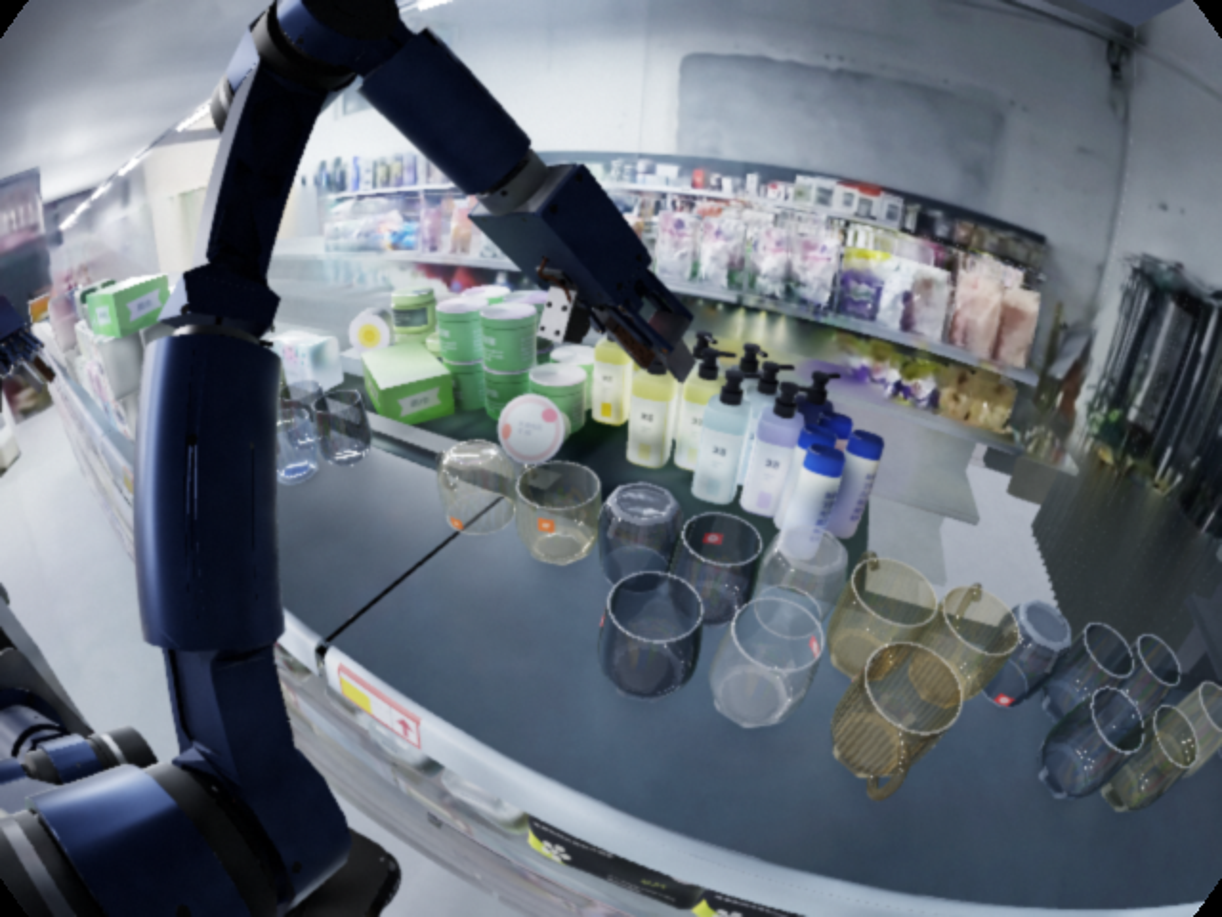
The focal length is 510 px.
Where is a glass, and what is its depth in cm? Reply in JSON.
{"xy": [554, 512], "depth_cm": 48.6}
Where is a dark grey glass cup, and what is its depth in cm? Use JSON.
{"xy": [634, 646], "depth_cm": 35.4}
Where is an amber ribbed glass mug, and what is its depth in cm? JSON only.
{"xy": [898, 734], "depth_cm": 27.7}
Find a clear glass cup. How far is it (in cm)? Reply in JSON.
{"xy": [753, 669], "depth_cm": 33.5}
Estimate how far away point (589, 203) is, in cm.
24.9
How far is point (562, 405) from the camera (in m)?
0.808
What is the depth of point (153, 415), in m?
0.121
